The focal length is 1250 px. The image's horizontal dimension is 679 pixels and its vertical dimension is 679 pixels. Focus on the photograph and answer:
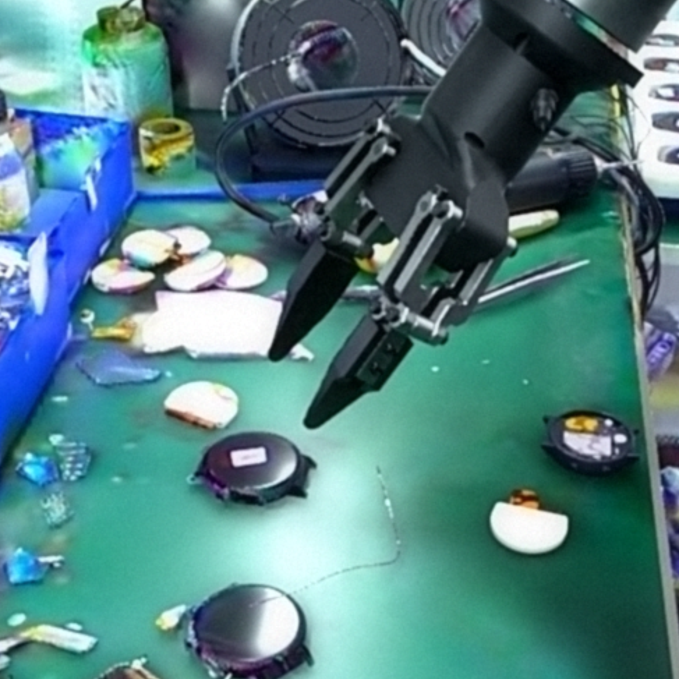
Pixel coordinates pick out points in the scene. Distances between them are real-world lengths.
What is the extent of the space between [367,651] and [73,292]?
0.295 metres

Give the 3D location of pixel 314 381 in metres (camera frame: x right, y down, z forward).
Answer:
(-0.013, 0.021, 0.639)

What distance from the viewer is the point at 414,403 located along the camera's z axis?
0.625 metres

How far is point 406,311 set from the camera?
0.494 m

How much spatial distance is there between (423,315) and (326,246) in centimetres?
7.8

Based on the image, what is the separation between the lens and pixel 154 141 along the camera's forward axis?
0.801 meters

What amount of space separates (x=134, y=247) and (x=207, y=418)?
0.160 m

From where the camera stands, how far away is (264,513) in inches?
21.89

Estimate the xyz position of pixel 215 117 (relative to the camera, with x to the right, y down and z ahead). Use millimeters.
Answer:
(-87, -156, 894)

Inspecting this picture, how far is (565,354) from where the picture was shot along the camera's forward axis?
26.14 inches

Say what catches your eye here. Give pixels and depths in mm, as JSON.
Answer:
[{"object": "white rounded disc", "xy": [103, 278], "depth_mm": 705}, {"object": "black round housing", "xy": [269, 476], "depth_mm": 559}, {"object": "white paper sheet", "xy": [205, 313], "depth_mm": 681}]

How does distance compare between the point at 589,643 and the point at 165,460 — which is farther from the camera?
the point at 165,460

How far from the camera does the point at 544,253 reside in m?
0.751

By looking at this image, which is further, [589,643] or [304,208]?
[304,208]

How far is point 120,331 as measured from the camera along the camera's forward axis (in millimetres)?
667

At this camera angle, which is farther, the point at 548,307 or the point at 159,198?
the point at 159,198

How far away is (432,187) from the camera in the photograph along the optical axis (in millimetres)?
506

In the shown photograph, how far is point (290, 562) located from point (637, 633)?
14.9 centimetres
